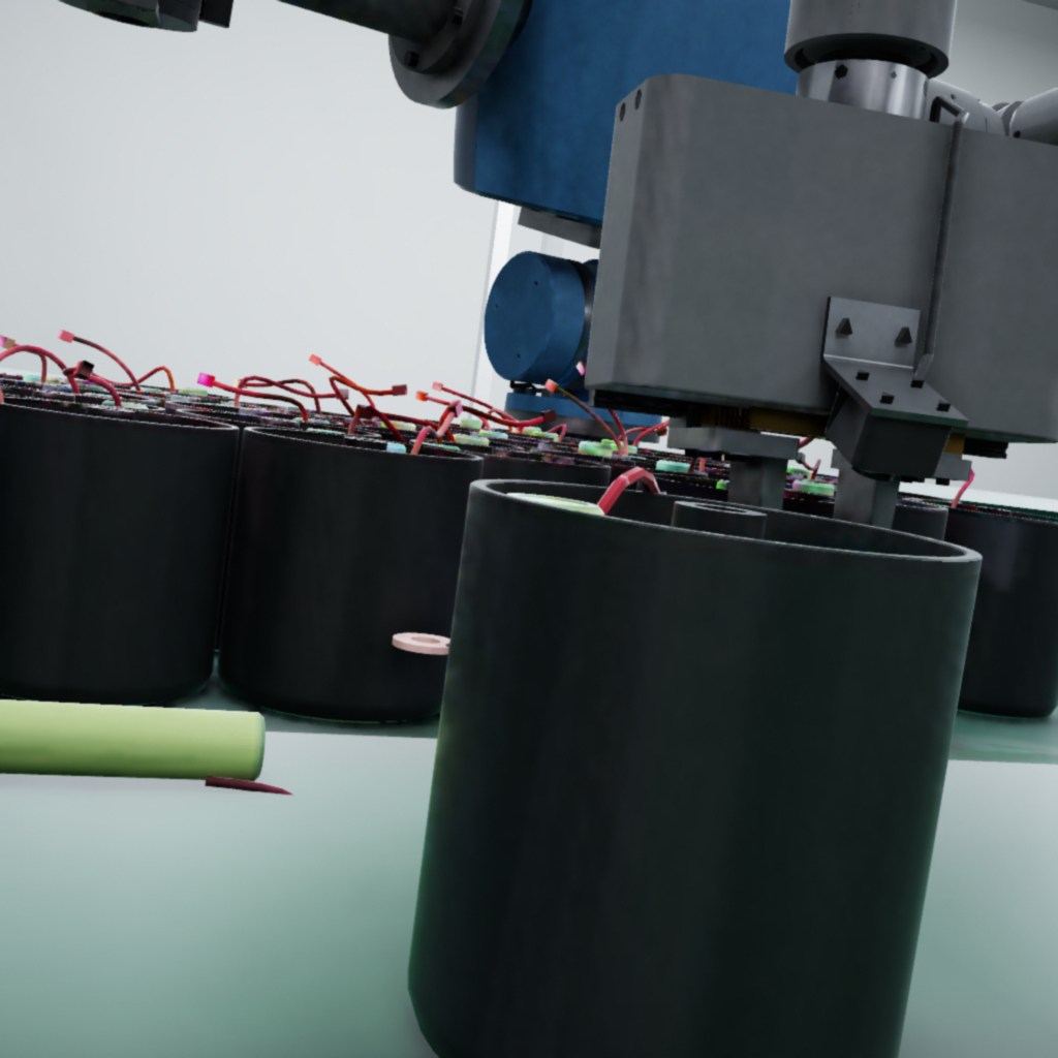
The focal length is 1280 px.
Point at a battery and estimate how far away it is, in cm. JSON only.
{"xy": [30, 743], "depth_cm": 27.1}
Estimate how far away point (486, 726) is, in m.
0.172
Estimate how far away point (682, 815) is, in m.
0.157
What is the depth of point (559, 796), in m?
0.162
